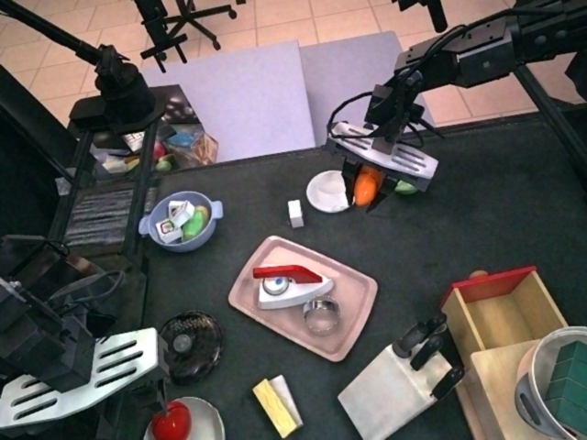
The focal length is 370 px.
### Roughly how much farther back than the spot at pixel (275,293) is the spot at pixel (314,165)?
17.4 centimetres

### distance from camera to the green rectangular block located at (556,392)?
37.7 centimetres

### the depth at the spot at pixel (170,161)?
117.8 centimetres

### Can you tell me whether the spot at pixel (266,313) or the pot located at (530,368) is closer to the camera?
the pot located at (530,368)

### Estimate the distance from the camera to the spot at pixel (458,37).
37.7 centimetres

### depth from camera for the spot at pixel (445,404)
50.4 centimetres

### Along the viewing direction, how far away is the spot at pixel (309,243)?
66.8 centimetres

